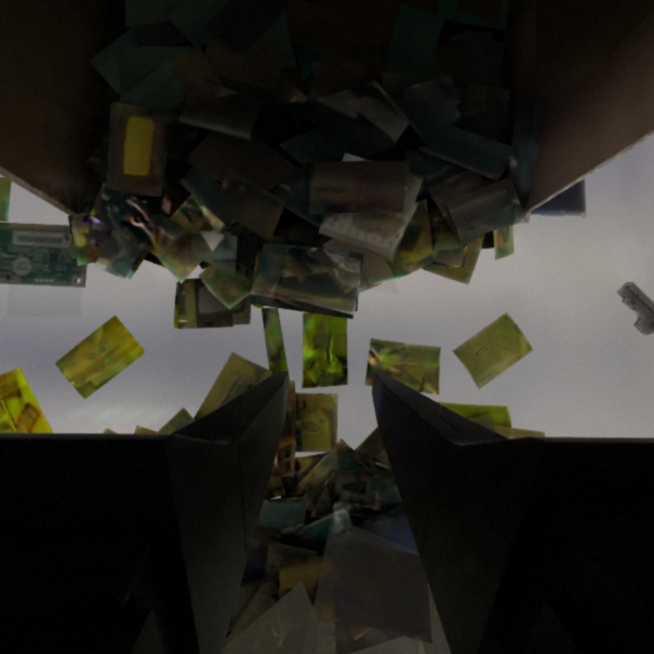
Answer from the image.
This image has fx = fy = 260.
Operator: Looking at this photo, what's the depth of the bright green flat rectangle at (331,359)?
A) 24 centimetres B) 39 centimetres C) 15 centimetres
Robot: C)
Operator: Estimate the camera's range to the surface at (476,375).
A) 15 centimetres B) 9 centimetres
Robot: A)
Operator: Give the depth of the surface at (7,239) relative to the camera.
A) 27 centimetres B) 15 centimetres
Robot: B)
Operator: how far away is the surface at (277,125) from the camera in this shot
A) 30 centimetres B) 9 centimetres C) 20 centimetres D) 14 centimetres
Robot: D)
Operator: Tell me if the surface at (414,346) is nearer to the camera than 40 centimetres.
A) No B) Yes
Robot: B)
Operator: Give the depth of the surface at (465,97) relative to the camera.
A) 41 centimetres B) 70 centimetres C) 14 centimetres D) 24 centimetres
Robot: C)
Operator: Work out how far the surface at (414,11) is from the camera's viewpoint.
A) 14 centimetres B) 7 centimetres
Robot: A)
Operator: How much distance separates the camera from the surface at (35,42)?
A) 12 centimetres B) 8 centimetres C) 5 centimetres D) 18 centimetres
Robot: A)
